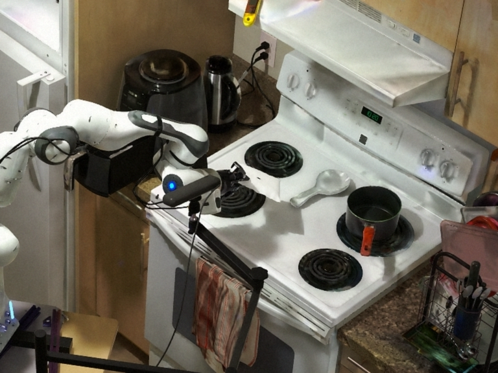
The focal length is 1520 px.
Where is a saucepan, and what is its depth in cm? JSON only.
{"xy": [366, 213], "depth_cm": 467.1}
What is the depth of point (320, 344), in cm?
442.6
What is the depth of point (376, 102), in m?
4.686
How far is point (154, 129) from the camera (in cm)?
415.7
